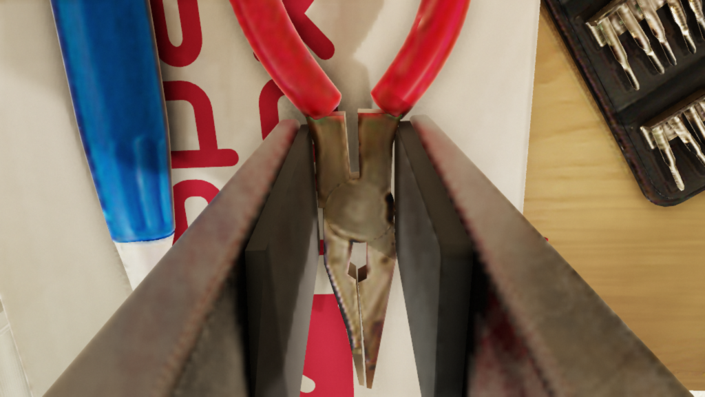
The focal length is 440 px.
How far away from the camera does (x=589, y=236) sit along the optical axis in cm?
17.4

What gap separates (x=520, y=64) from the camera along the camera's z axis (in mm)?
99

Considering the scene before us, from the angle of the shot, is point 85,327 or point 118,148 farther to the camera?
point 85,327

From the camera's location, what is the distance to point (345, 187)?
0.284 feet

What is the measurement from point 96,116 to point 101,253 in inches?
1.63

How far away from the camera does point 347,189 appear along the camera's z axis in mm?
87

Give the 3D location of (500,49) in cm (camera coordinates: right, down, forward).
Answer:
(3.3, -3.3, 9.8)

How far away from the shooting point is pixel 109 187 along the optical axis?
9.6 centimetres

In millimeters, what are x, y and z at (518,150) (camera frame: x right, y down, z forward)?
(40, -12, 105)

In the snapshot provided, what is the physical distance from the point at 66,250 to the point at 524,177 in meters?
0.12

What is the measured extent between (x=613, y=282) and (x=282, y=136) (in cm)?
16.5

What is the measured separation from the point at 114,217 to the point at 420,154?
2.82 inches

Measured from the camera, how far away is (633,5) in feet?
0.47

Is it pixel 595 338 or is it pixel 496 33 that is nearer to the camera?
pixel 595 338

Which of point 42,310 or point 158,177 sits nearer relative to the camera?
point 158,177

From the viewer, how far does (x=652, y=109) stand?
15.4 centimetres

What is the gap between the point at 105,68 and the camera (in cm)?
8.9
